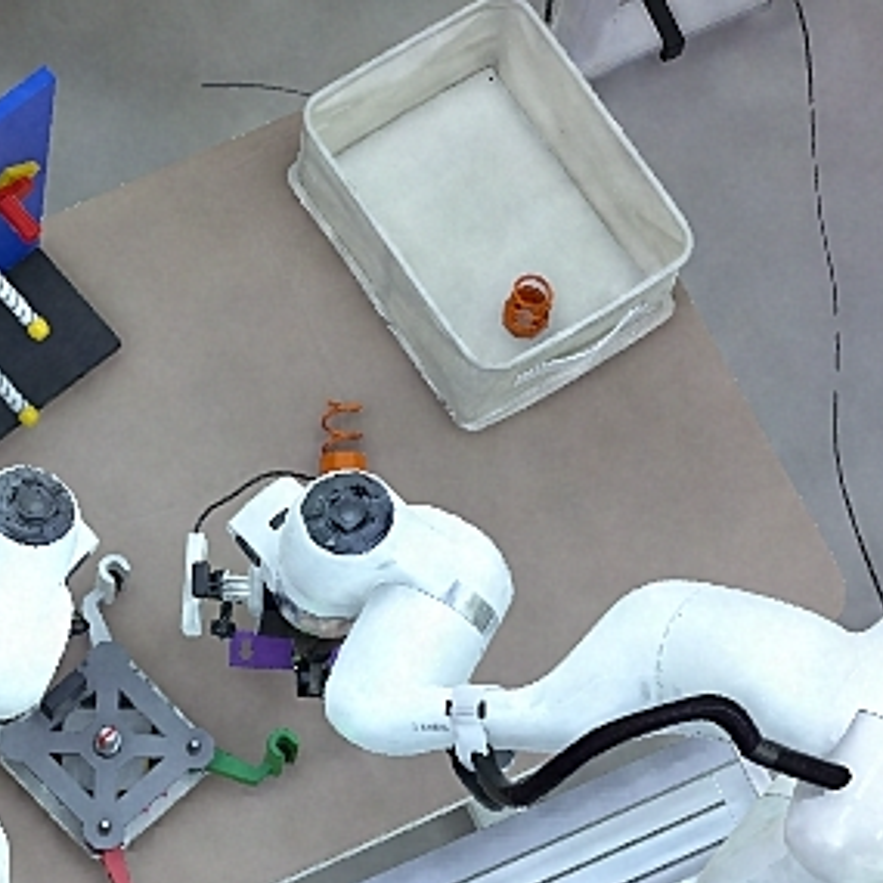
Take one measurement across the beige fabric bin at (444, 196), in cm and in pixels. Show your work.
Real size ≈ 31.5 cm
Opposite edges: (384, 52), (598, 361)
Apparent size = sqrt((598 - 384)^2 + (361 - 52)^2) = 376 px
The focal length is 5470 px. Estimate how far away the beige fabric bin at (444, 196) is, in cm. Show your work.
Distance from the camera = focal length * real size / apparent size = 5470 * 31.5 / 376 = 458.3 cm
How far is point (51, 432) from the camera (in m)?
4.559
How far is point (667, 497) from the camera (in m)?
4.565
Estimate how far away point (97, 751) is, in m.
4.438
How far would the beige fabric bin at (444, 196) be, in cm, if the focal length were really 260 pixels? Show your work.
Distance from the camera = focal length * real size / apparent size = 260 * 31.5 / 376 = 21.8 cm
